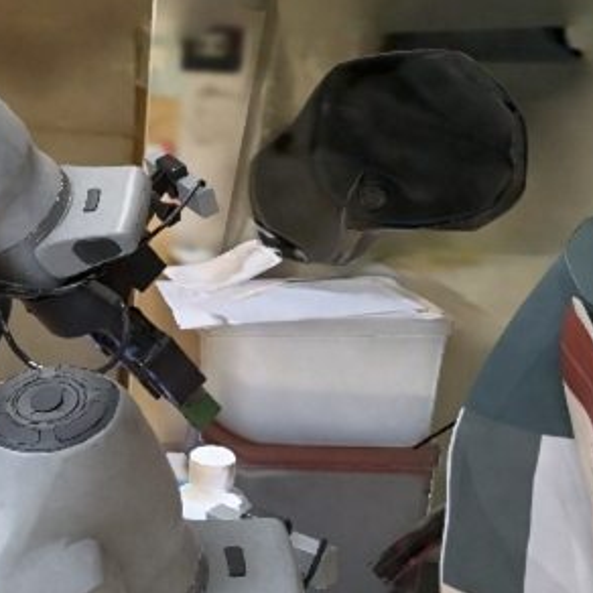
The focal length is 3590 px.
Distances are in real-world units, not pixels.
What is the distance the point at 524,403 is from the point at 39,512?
370 millimetres

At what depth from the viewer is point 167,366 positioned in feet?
8.080

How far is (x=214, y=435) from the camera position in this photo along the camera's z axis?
2.822 metres

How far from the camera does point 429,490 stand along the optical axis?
286.4 cm

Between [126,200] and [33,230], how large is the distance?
66 mm

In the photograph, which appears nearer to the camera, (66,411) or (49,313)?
(66,411)

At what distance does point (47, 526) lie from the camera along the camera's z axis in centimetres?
172.0

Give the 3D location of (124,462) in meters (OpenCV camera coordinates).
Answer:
(-0.083, 0.080, 1.734)

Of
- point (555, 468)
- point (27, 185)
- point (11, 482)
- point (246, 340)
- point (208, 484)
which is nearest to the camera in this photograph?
point (11, 482)

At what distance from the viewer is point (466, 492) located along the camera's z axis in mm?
2019

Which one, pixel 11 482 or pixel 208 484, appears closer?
pixel 11 482

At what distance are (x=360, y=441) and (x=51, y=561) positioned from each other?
3.737 ft

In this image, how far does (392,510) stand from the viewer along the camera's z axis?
2865mm

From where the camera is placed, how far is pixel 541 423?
198.5cm

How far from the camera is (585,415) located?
194.9 centimetres

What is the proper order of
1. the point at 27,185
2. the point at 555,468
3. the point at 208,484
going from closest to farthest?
1. the point at 555,468
2. the point at 27,185
3. the point at 208,484

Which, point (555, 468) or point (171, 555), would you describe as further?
point (555, 468)

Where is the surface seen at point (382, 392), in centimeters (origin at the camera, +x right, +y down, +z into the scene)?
(6.8, 7.6, 283.5)

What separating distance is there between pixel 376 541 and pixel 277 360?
0.179m

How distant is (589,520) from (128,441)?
0.363 m

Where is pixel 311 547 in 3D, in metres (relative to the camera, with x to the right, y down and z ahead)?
(0.008, 0.133, 1.912)

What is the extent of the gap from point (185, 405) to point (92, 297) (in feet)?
0.383

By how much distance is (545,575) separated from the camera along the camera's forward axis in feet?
6.604
